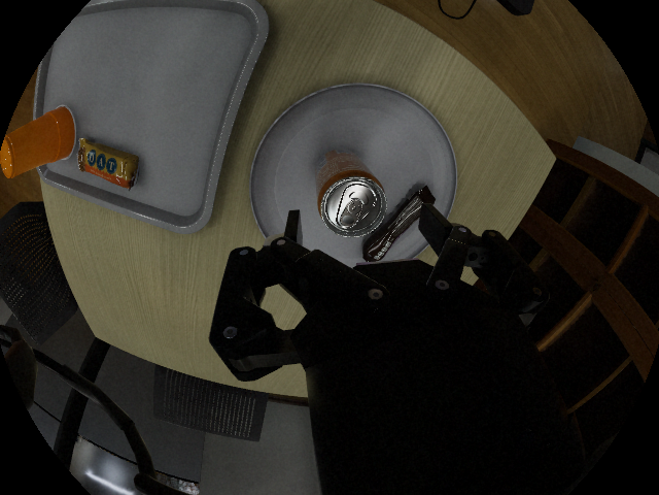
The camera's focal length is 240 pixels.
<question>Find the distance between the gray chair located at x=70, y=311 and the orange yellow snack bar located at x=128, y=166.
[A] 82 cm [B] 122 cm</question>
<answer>[A]</answer>
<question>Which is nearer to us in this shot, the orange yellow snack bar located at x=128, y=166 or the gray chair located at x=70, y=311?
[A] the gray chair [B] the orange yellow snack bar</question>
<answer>[B]</answer>
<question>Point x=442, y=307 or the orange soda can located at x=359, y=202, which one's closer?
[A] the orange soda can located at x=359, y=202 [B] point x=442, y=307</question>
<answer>[B]</answer>
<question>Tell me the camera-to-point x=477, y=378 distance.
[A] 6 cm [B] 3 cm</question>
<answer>[B]</answer>
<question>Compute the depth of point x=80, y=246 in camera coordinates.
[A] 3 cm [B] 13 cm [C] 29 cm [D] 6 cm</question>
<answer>[C]</answer>
